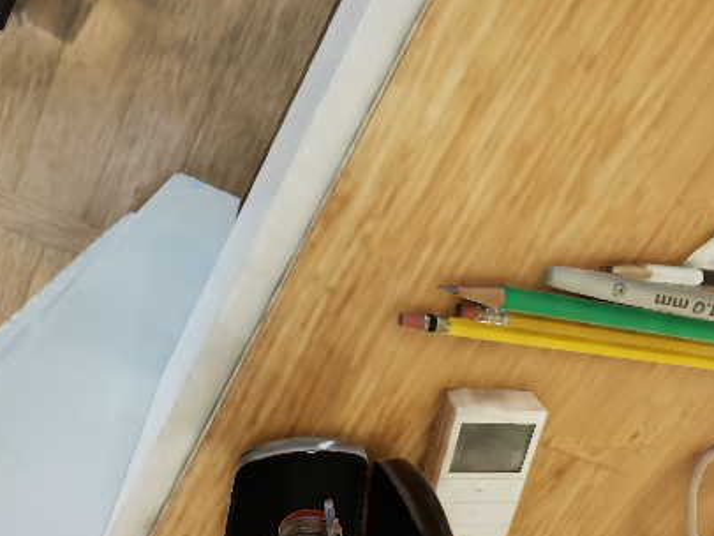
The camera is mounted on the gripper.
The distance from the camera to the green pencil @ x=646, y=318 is 20cm.
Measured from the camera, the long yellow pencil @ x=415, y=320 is 18cm away.
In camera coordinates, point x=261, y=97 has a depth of 80cm.
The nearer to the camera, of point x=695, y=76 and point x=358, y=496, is point x=695, y=76.
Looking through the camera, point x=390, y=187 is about 16cm away.
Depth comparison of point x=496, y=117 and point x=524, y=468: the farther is point x=524, y=468.
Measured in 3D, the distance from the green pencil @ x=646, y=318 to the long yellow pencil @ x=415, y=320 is 10cm.
